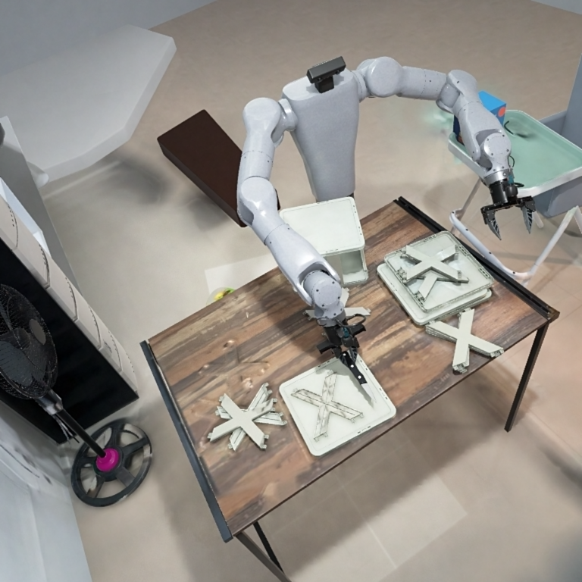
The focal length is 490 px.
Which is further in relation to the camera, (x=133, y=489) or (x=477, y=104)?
(x=133, y=489)

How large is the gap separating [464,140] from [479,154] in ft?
0.342

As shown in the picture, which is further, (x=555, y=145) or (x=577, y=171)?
(x=555, y=145)

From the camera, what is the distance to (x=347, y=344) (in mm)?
1272

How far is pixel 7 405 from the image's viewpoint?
2.051 metres

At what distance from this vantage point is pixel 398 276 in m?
1.560

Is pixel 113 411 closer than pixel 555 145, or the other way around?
pixel 555 145

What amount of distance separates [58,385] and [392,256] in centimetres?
151.3

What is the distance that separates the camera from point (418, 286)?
5.028 ft

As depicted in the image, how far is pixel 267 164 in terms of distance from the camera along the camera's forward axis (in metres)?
1.394

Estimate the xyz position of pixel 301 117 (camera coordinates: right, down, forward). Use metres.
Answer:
(0.033, -0.516, 1.467)

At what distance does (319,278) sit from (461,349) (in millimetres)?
464

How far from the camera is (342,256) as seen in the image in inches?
68.11

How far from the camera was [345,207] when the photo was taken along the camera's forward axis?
1.637 m

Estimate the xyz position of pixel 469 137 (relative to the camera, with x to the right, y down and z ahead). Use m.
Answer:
(0.528, -0.454, 1.461)

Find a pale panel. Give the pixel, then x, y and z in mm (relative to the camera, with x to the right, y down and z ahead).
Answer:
[353, 398], at (173, 297, 1368)

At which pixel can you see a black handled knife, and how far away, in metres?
[364, 381], 1.337 metres

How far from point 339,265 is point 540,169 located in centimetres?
83.7

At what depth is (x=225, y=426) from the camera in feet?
4.518
